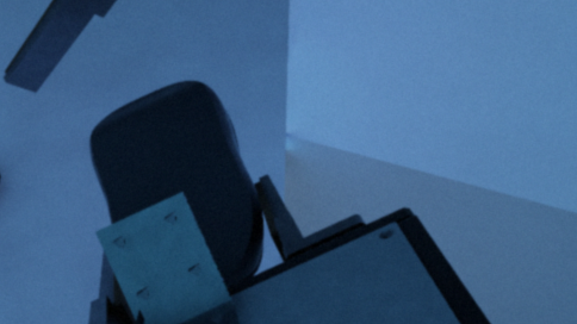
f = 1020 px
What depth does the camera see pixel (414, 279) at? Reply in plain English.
Roughly 0.263 meters.
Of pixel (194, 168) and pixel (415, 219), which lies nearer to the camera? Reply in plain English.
That's pixel (415, 219).
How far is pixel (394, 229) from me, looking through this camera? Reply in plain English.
0.289 meters, roughly.
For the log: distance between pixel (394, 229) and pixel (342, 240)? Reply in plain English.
approx 0.016 meters
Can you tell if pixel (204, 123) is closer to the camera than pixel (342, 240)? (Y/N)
N.
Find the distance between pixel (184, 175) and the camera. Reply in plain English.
It's about 0.383 meters away.
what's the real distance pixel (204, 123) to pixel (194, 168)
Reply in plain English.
It's about 0.021 meters.
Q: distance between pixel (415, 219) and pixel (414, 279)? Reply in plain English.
Looks like 0.029 meters.
